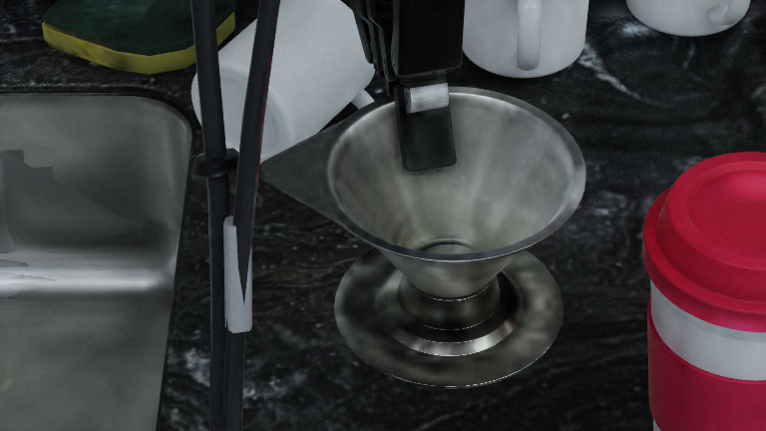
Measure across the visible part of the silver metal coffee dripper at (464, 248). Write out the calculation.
True span: about 12.9 cm
Edge pixels: (385, 97), (526, 367)
Span in the image = sqrt((526 - 385)^2 + (367 - 97)^2) = 305 px
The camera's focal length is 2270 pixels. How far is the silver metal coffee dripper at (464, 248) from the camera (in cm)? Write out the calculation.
Distance = focal length * true span / span in the image = 2270 * 12.9 / 305 = 96.0 cm
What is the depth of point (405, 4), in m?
0.90
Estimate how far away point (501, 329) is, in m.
0.96
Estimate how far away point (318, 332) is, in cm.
115.5
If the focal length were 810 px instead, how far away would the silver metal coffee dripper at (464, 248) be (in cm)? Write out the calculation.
Distance = focal length * true span / span in the image = 810 * 12.9 / 305 = 34.3 cm
